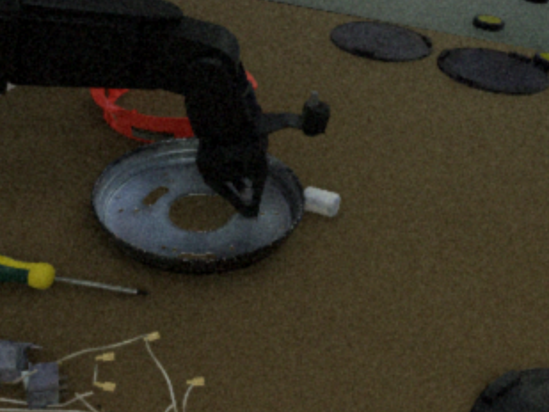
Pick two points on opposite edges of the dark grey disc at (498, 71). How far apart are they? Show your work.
Real size ≈ 20.6 cm
Opposite edges: (437, 64), (548, 78)
Size in the image = √((548 - 437)² + (78 - 64)²) = 112 px
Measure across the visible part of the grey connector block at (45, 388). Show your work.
Real size ≈ 3.3 cm
Opposite edges: (42, 362), (48, 404)
Size in the image = √((48 - 42)² + (404 - 362)²) = 42 px
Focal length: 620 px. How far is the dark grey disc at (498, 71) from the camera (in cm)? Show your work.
Depth = focal length × real size / size in the image = 620 × 20.6 / 112 = 114.0 cm
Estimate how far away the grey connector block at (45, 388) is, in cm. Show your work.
Depth = focal length × real size / size in the image = 620 × 3.3 / 42 = 48.7 cm
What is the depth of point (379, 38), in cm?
126.0
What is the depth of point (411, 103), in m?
1.02
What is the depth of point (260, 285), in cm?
63.8
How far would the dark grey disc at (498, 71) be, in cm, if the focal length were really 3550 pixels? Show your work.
Depth = focal length × real size / size in the image = 3550 × 20.6 / 112 = 652.9 cm
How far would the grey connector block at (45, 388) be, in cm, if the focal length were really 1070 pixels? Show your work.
Depth = focal length × real size / size in the image = 1070 × 3.3 / 42 = 84.1 cm
